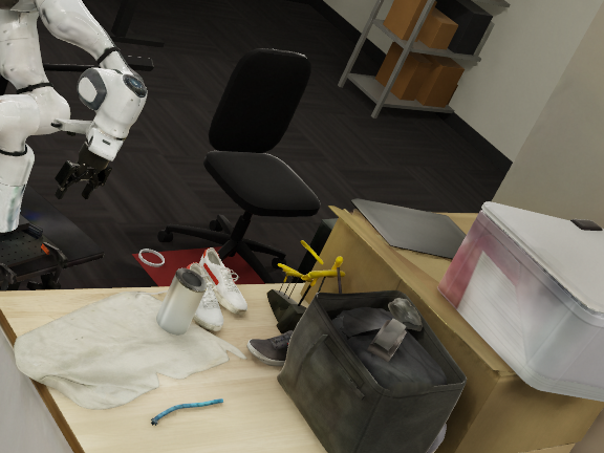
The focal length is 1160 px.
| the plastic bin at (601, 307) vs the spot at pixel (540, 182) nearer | plastic bin at (601, 307) |
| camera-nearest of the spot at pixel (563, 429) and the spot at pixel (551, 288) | spot at pixel (551, 288) |
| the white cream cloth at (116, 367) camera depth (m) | 2.94 |
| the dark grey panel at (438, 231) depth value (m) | 3.60 |
